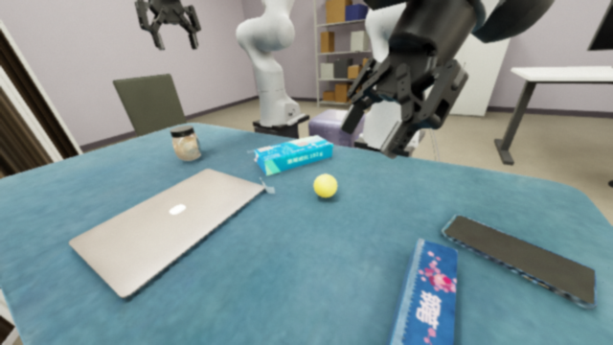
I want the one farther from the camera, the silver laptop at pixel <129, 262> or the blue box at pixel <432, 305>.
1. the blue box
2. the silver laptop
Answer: 2
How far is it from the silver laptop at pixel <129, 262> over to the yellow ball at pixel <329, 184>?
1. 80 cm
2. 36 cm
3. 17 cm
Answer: 2
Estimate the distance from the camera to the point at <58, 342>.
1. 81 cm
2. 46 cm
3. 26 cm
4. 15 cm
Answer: 3
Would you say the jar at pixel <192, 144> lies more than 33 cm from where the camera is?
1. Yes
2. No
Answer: 1
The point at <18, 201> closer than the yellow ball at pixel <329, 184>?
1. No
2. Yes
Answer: 1
